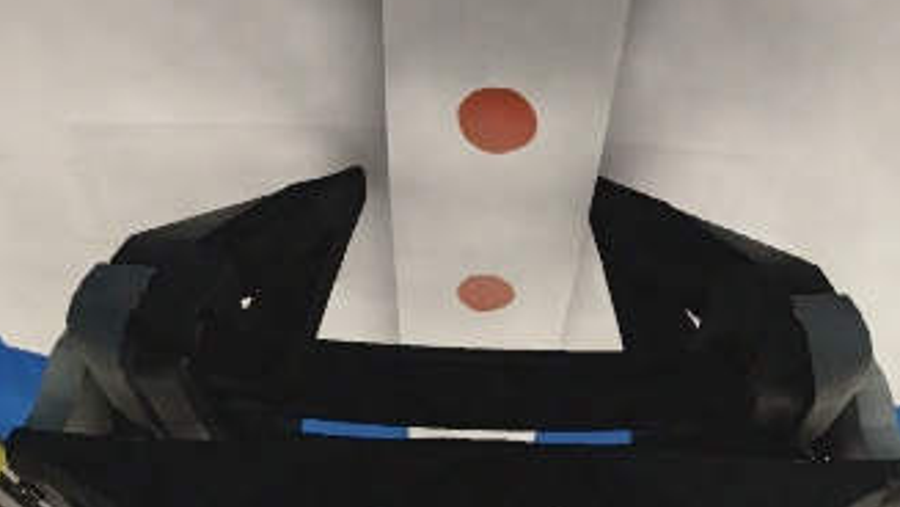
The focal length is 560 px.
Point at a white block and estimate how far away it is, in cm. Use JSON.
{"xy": [494, 6], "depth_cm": 11.7}
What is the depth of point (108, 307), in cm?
7.7
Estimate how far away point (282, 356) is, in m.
0.09
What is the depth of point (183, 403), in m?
0.08
